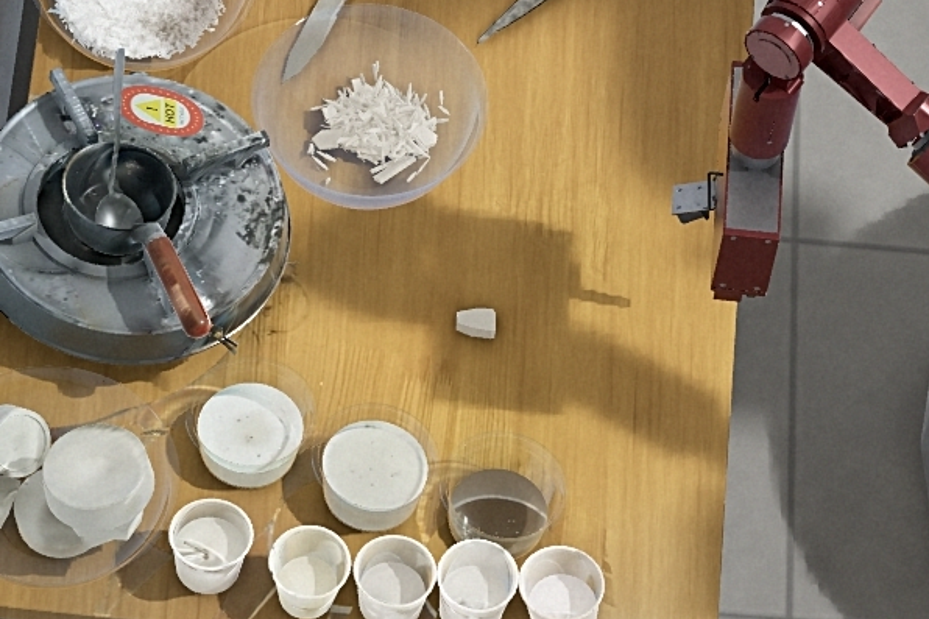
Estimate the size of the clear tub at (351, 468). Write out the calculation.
Physical size ≈ 10.0 cm
Opposite edges: (355, 405), (401, 523)
Apparent size = √((401 − 355)² + (523 − 405)²) = 127 px
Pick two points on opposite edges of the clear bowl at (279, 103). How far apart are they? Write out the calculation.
Physical size ≈ 17.8 cm
Opposite edges: (291, 24), (445, 179)
Apparent size = √((445 − 291)² + (179 − 24)²) = 218 px
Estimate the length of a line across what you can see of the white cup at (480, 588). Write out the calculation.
Physical size ≈ 6.1 cm
Opposite edges: (439, 588), (515, 588)
Apparent size = 515 − 439 = 76 px
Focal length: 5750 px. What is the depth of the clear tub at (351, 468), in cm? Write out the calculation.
Depth = focal length × physical size ÷ apparent size = 5750 × 10.0 ÷ 127 = 452.8 cm
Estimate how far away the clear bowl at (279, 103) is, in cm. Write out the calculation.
Depth = focal length × physical size ÷ apparent size = 5750 × 17.8 ÷ 218 = 469.5 cm
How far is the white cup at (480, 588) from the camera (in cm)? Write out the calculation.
Depth = focal length × physical size ÷ apparent size = 5750 × 6.1 ÷ 76 = 461.5 cm
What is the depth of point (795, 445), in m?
5.21
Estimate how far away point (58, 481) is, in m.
4.42
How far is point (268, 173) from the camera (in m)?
4.61
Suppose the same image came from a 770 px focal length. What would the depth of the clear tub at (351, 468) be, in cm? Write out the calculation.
Depth = focal length × physical size ÷ apparent size = 770 × 10.0 ÷ 127 = 60.6 cm
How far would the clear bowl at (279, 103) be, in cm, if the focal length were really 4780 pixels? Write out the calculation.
Depth = focal length × physical size ÷ apparent size = 4780 × 17.8 ÷ 218 = 390.3 cm
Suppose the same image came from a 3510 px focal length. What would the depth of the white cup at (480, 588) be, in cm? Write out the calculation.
Depth = focal length × physical size ÷ apparent size = 3510 × 6.1 ÷ 76 = 281.7 cm
